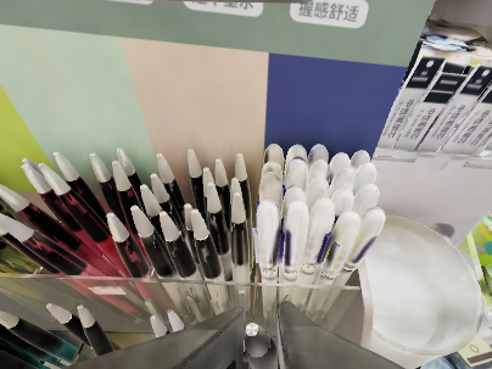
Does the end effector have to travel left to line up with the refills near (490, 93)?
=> no
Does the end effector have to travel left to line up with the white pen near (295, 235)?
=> no
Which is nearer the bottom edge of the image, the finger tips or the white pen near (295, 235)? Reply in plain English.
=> The finger tips are nearer the bottom of the image than the white pen near (295, 235).
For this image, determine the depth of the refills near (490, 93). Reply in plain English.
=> About 27.5 cm from the camera.
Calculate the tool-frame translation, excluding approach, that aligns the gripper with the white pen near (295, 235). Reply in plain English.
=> It's 1.2 cm right and 1.7 cm up.
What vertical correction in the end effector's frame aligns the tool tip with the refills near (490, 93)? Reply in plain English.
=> Move 11.1 cm up.
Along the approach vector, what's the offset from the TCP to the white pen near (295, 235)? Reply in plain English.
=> That'd be 4.1 cm.
